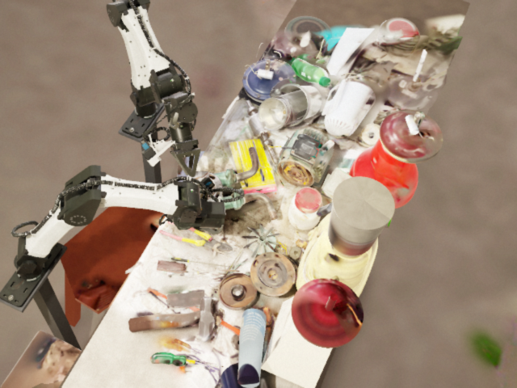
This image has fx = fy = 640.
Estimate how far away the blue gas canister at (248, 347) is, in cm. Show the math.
Actual size ≈ 5.8 cm
Edge pixels: (239, 346), (262, 349)
Size in the image = √((262 - 239)² + (349 - 346)²) = 23 px
Depth = focal length × actual size / size in the image = 640 × 5.8 / 23 = 161.4 cm
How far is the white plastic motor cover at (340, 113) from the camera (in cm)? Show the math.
Actual size ≈ 19.5 cm
Edge pixels: (328, 131), (363, 81)
Size in the image = √((363 - 328)² + (131 - 81)²) = 61 px
Depth = focal length × actual size / size in the image = 640 × 19.5 / 61 = 204.6 cm
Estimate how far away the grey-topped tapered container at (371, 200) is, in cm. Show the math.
Actual size ≈ 13.5 cm
Edge pixels: (332, 198), (378, 235)
Size in the image = √((378 - 332)² + (235 - 198)²) = 59 px
Depth = focal length × actual size / size in the image = 640 × 13.5 / 59 = 146.4 cm
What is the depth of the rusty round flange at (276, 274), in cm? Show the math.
Actual size ≈ 12.4 cm
Edge pixels: (250, 274), (295, 274)
Size in the image = 295 - 250 = 45 px
Depth = focal length × actual size / size in the image = 640 × 12.4 / 45 = 176.4 cm
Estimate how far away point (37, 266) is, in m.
1.634
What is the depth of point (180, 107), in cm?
163.4
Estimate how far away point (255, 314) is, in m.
1.658
